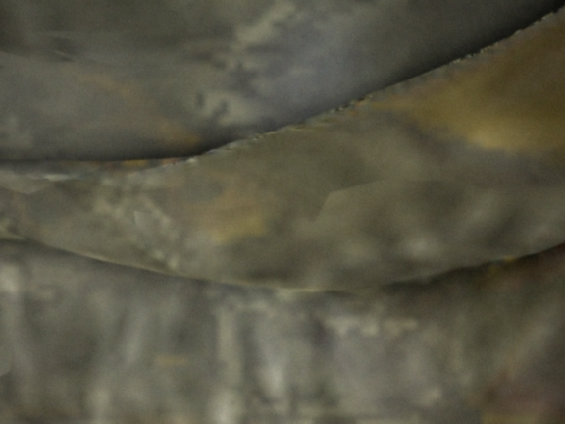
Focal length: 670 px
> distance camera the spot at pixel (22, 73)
Its depth is about 54 mm.
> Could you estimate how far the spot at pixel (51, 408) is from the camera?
Roughly 65 mm.
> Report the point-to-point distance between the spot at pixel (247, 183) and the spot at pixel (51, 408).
Around 39 mm.
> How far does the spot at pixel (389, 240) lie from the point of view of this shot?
The spot at pixel (389, 240) sits about 39 mm away.
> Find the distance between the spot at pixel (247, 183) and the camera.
That's 39 mm.
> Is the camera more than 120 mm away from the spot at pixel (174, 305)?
no
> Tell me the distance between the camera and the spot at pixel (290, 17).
45 mm from the camera.
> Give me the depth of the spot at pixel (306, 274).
43 mm or so.
